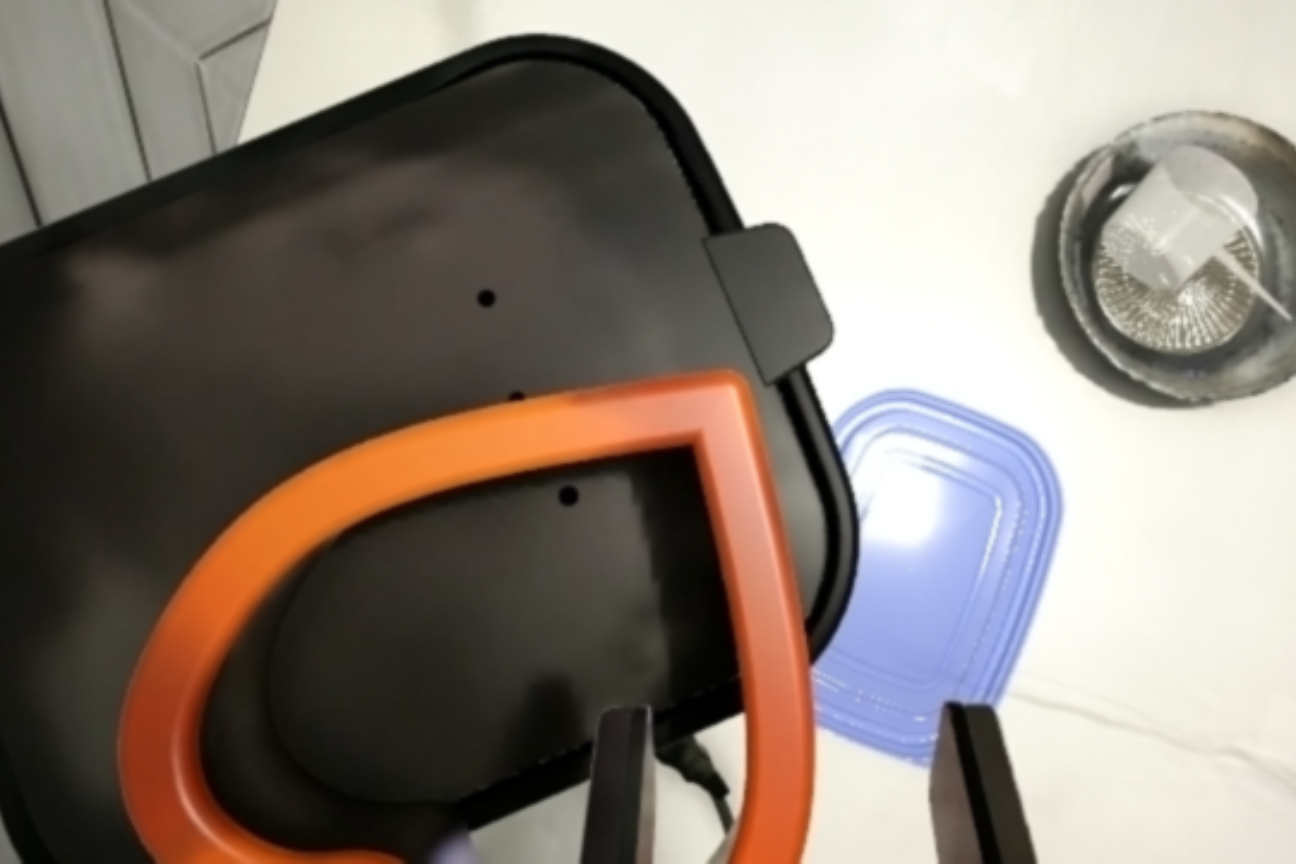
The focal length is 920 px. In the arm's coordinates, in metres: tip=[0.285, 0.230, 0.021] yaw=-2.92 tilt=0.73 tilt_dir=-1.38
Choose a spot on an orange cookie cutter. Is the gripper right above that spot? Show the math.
Orange cookie cutter: at (212, 639)
Where the gripper would land: (788, 726)
Error right in the picture ≈ -0.081 m
Error up in the picture ≈ 0.013 m
Picture right, in the arm's axes = (cos(yaw), sin(yaw)) = (cos(-2.92), sin(-2.92)) = (-0.976, -0.220)
Picture up, in the arm's axes = (-sin(yaw), cos(yaw)) = (0.220, -0.976)
Move = error right * picture right + error up * picture up = -0.081 * (-0.976, -0.220) + 0.013 * (0.220, -0.976) = (0.082, 0.005) m
Target = tip + move = (0.285, 0.230) + (0.082, 0.005) = (0.367, 0.235) m
Length of the move = sqrt(0.082^2 + 0.005^2) = 0.082 m
Lined up (within 0.02 m)? 0.082 >= 0.02, so no
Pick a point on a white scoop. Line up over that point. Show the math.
White scoop: at (1201, 193)
Where the gripper would land: (788, 726)
Error right in the picture ≈ 0.201 m
Error up in the picture ≈ 0.168 m
Picture right, in the arm's axes = (cos(yaw), sin(yaw)) = (cos(-2.92), sin(-2.92)) = (-0.976, -0.220)
Picture up, in the arm's axes = (-sin(yaw), cos(yaw)) = (0.220, -0.976)
Move = error right * picture right + error up * picture up = 0.201 * (-0.976, -0.220) + 0.168 * (0.220, -0.976) = (-0.159, -0.208) m
Target = tip + move = (0.285, 0.230) + (-0.159, -0.208) = (0.126, 0.022) m
Length of the move = sqrt((-0.159)^2 + (-0.208)^2) = 0.262 m
Lined up before the move (within 0.02 m)? 0.262 >= 0.02, so no
